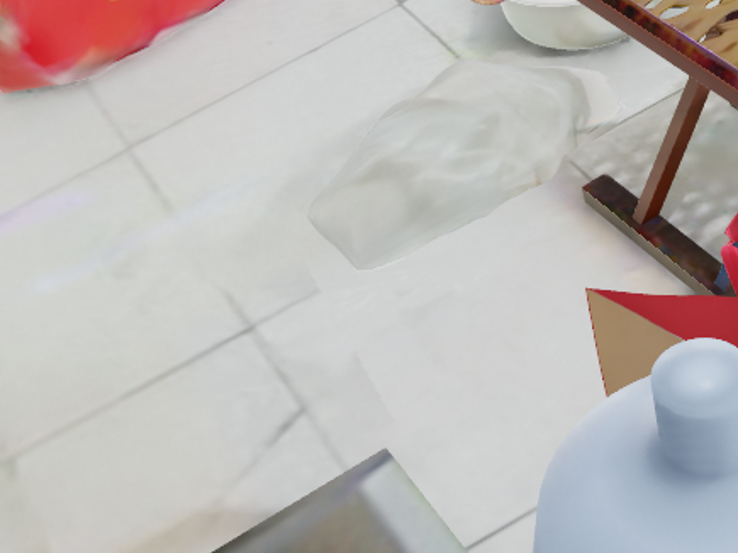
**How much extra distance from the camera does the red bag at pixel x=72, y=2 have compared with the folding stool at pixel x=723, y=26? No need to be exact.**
0.7 m

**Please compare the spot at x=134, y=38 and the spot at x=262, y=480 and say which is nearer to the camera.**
The spot at x=262, y=480

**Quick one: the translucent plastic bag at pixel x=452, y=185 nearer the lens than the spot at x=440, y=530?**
No

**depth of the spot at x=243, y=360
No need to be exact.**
1.7 m

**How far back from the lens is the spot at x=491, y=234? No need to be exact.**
1.8 m

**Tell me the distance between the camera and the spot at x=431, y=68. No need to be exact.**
2.0 m

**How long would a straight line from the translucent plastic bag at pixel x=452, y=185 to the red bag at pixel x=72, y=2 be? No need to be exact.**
0.6 m

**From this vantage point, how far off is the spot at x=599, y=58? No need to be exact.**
1.9 m

